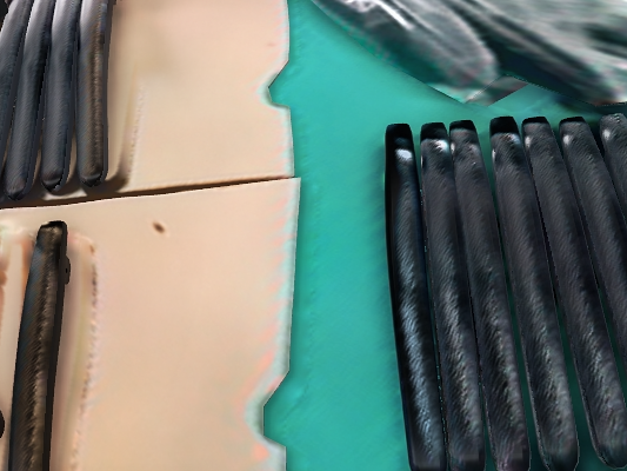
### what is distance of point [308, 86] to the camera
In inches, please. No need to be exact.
22in

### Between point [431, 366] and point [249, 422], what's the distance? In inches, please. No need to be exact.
5in

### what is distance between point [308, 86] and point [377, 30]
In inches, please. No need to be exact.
3in

